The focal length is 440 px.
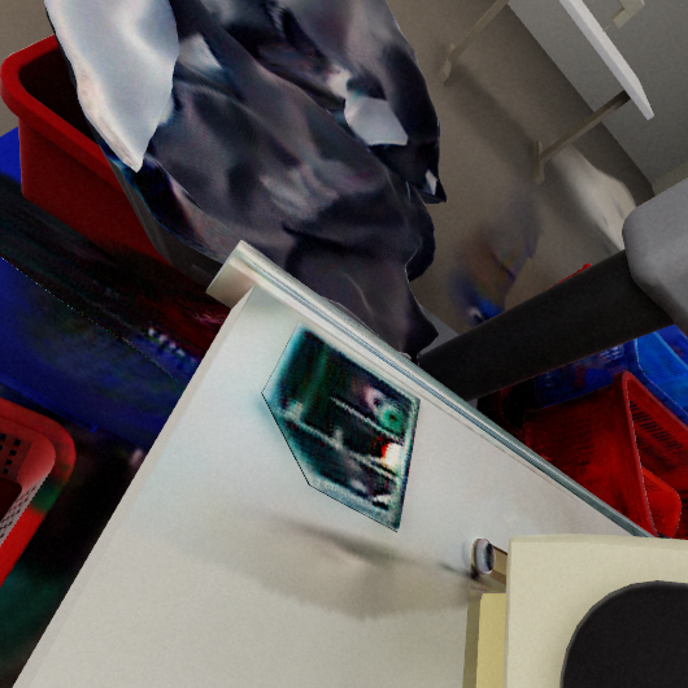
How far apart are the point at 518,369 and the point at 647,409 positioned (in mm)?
654

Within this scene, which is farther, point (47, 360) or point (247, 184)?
point (47, 360)

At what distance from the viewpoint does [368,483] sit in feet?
0.955

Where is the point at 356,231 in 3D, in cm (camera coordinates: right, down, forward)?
(1.7, -14.4, 56.2)

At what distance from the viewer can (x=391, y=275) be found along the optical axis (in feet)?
1.894

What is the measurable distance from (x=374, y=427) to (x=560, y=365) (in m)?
0.535

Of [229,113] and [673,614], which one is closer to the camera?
[673,614]

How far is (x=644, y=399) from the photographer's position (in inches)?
43.94

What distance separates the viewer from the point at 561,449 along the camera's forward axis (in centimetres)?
111.2

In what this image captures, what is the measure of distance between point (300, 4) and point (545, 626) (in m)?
0.709

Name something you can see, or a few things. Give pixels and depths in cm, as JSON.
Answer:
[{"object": "dark green panel", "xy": [353, 425], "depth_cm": 30.3}, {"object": "white cloth", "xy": [117, 39], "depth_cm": 44.6}]

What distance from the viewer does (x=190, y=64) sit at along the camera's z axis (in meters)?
0.522

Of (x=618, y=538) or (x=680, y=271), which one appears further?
(x=680, y=271)

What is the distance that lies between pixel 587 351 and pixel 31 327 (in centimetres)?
83.2

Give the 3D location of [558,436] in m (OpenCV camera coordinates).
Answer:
(0.564, 0.242, 1.138)

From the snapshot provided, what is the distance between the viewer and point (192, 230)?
39.9cm

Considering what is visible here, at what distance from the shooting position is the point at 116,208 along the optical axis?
0.555 m

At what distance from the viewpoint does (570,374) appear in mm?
1273
